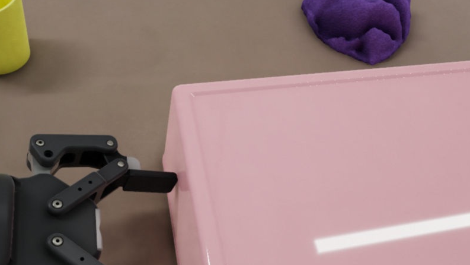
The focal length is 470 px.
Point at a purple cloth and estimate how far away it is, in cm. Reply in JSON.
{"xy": [374, 22], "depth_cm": 53.5}
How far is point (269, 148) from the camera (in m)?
0.336
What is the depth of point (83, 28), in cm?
52.7
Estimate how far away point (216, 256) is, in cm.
28.5
